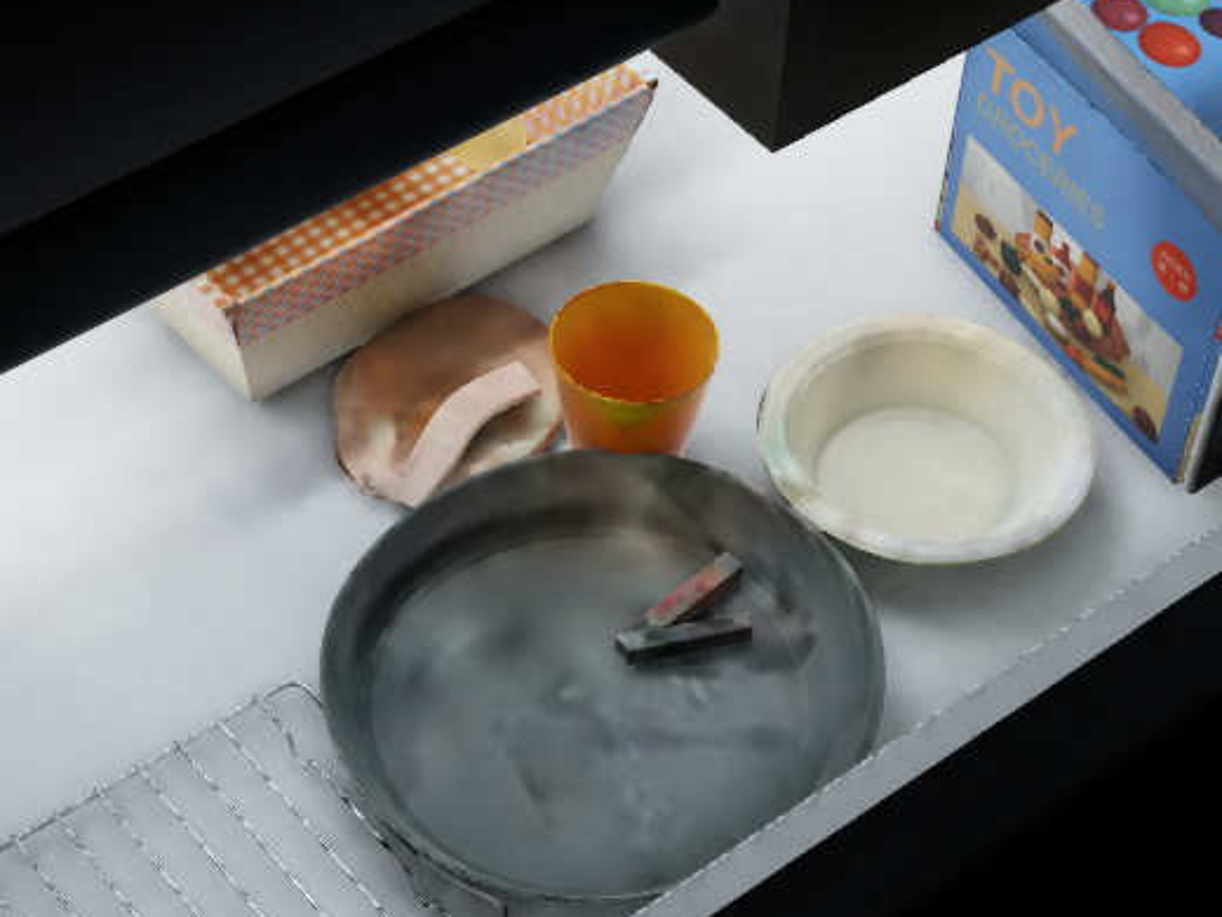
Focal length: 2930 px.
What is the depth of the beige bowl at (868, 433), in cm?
137.0
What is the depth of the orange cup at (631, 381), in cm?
143.9
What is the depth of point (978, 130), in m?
1.441
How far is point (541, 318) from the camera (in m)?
1.471
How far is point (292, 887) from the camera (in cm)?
123.9
